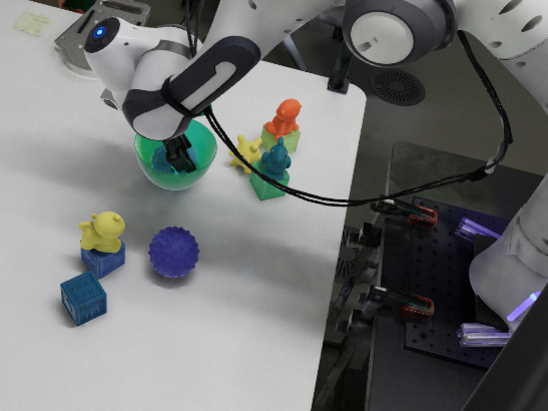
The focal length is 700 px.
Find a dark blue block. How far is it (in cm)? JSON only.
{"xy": [84, 302], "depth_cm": 107.0}
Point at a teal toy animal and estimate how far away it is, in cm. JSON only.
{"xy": [278, 158], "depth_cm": 123.8}
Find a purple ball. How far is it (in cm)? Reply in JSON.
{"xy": [175, 262], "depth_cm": 112.8}
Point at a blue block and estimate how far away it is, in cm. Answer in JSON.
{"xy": [102, 261], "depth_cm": 113.2}
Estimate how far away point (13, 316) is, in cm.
110.0
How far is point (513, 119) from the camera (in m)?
2.58
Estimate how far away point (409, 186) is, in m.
1.25
